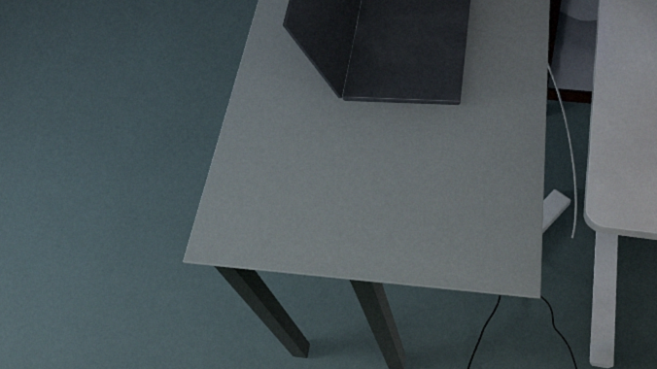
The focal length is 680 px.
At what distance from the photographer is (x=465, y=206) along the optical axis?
1147 mm

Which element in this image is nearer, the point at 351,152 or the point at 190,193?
the point at 351,152

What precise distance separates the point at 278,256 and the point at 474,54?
53.3 centimetres

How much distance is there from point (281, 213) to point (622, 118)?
0.62 m

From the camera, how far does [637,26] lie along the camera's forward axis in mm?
1280

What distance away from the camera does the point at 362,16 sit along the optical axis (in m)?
1.37

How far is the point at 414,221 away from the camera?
1150 mm

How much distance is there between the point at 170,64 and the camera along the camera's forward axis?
2.43 metres

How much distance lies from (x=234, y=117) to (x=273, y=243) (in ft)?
0.94

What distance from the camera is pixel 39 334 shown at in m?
2.01

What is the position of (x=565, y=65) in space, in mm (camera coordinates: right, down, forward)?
(638, -321, 1840)

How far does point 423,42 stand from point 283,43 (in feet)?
0.94

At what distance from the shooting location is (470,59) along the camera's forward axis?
50.77 inches

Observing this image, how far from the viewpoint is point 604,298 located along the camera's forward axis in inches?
67.91

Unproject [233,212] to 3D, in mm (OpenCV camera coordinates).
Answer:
(-170, 50, 1225)

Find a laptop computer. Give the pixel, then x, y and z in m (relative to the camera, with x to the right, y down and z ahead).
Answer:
(421,9), at (0.184, -0.348, 1.353)

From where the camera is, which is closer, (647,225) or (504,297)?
(647,225)

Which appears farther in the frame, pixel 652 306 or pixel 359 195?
pixel 652 306
